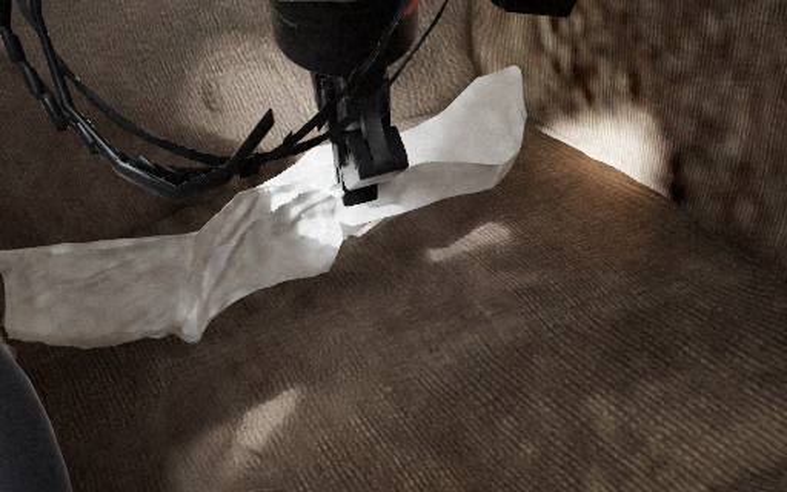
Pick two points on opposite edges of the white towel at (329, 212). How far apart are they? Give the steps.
Real size ≈ 34.9 cm
Endpoints: (6, 330), (520, 143)
Apparent size = sqrt((520 - 6)^2 + (330 - 143)^2) = 547 px
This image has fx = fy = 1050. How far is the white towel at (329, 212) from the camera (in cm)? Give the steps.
Distance from the camera = focal length * real size / apparent size = 1050 * 34.9 / 547 = 67.0 cm
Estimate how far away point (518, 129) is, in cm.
69.5
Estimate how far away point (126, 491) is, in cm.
59.1
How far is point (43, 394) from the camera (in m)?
0.686
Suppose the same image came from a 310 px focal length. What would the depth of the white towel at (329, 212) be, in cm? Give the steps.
Distance from the camera = focal length * real size / apparent size = 310 * 34.9 / 547 = 19.8 cm
